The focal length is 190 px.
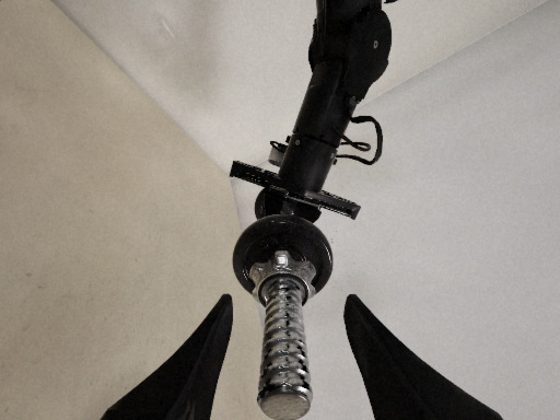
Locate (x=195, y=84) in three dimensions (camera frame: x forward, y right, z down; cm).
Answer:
(62.8, -28.5, -42.1)

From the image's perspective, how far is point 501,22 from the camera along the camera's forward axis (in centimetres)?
76.3

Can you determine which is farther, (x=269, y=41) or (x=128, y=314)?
(x=269, y=41)

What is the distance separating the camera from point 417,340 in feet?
1.477

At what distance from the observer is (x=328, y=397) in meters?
0.462

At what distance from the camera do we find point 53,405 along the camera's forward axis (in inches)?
7.20

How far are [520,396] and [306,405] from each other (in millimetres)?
606

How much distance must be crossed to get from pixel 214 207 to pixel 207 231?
140mm

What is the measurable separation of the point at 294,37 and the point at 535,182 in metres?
0.809

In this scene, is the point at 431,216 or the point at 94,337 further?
the point at 431,216

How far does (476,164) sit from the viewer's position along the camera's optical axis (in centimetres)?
57.4

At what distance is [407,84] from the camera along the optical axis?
822 mm

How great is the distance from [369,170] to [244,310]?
64.5 cm

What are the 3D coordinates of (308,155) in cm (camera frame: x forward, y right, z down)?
(19.7, 3.1, -5.7)

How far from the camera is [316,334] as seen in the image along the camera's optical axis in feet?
1.743

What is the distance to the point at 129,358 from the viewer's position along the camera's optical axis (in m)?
0.254

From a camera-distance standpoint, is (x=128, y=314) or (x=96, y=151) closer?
(x=128, y=314)
